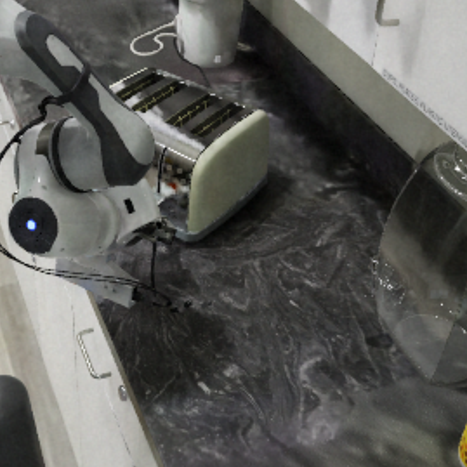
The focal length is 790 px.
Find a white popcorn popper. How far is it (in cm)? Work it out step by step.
Pixel: (209, 47)
Edges: (173, 23), (239, 26)
Size in the image = sqrt((239 - 173)^2 + (26 - 23)^2) = 66 px
Physical size: about 15.1 cm
Distance from the camera = focal length * physical size / size in the image = 790 * 15.1 / 66 = 180.7 cm
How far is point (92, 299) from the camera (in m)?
1.231
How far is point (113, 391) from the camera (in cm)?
125.5
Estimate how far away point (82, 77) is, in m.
0.914
